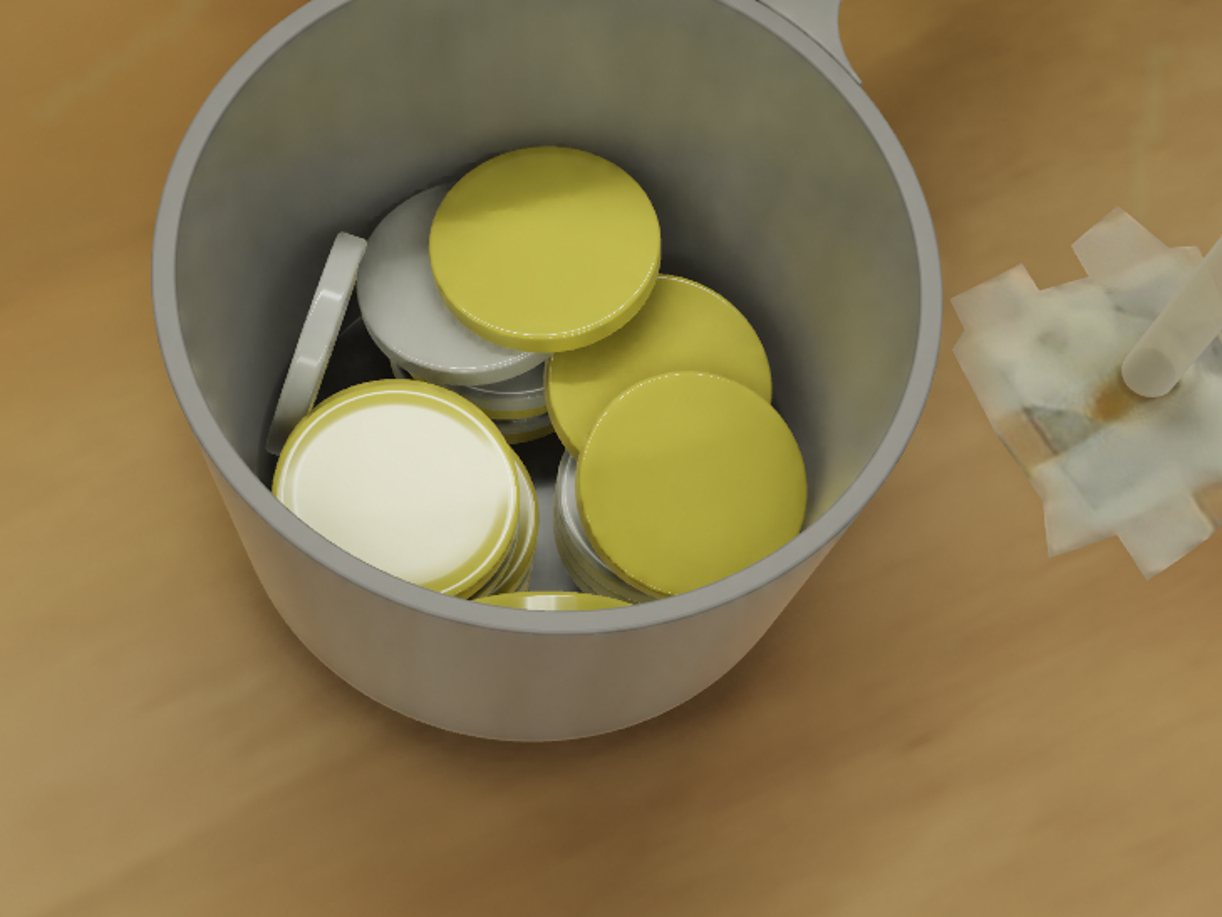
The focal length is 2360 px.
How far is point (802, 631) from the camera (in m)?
0.305
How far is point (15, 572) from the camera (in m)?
0.295
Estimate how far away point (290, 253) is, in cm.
29.2
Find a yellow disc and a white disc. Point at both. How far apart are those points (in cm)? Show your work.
Yellow disc: at (503, 262), depth: about 29.3 cm
White disc: at (342, 255), depth: about 28.5 cm
Difference in the image plane: about 1.9 cm
Depth difference = 29.3 - 28.5 = 0.8 cm
Straight-line distance = sqrt(difference in the image plane^2 + depth difference^2) = sqrt(1.9^2 + 0.8^2) = 2.1 cm
